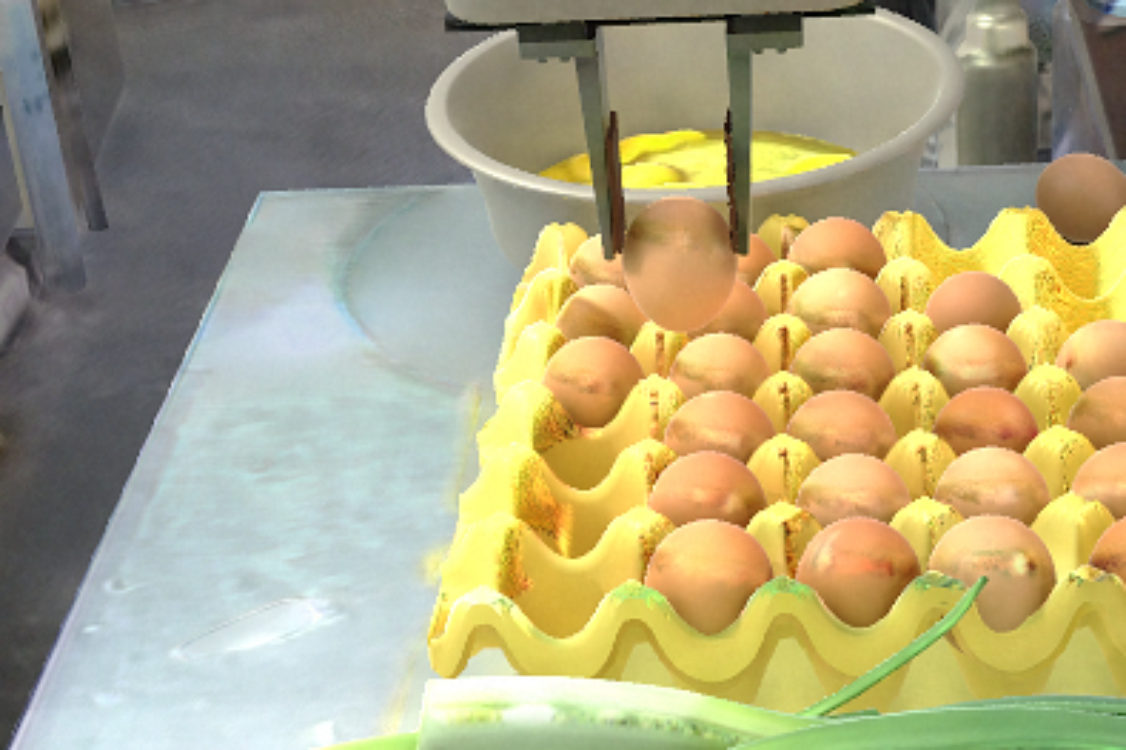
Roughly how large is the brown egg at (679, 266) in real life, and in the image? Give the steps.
Physical span: about 5.1 cm
Endpoints: (679, 197), (679, 333)
Span in the image = 333 - 197 = 136 px
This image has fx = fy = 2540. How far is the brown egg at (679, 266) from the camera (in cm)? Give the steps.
Depth = focal length * physical span / span in the image = 2540 * 5.1 / 136 = 95.2 cm
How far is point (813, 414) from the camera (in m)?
0.941
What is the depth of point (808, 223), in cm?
109.8
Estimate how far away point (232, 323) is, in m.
1.189
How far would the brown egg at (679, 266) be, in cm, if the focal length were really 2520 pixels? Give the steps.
Depth = focal length * physical span / span in the image = 2520 * 5.1 / 136 = 94.5 cm
